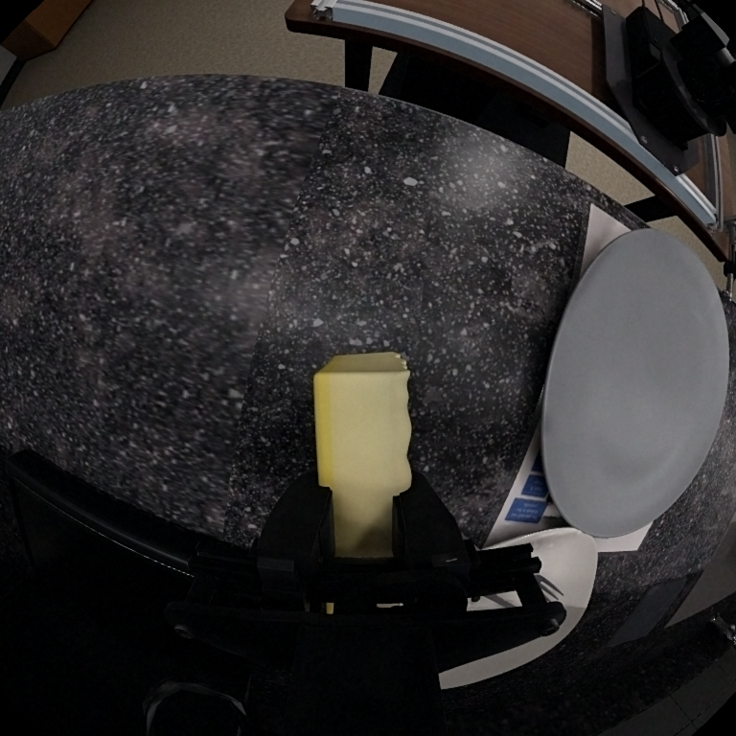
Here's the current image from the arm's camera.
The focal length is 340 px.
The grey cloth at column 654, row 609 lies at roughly 275 millimeters from the camera.
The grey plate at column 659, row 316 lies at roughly 203 millimeters from the camera.
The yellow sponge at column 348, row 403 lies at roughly 98 millimeters from the camera.
